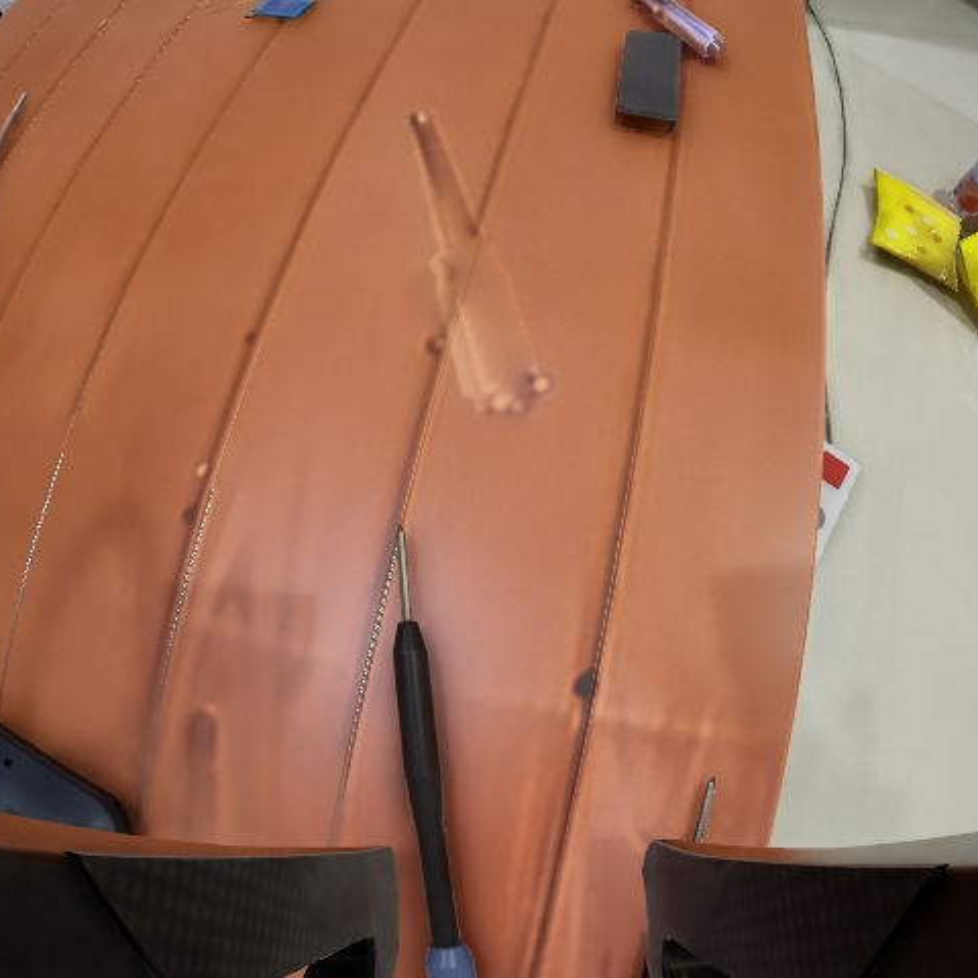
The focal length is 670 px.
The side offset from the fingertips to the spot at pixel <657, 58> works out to 5.1 cm right.
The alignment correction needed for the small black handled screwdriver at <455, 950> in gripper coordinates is 1.8 cm left and 5.9 cm down.
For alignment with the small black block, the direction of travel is right.
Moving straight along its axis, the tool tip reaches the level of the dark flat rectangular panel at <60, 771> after 7.6 cm.
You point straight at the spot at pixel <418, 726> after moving 2.7 cm left and 0.1 cm up.
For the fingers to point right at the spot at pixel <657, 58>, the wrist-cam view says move up.
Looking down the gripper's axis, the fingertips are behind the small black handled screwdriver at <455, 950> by 7.6 cm.
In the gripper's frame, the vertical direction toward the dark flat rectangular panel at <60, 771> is down.
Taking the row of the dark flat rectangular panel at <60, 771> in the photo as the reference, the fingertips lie below it.
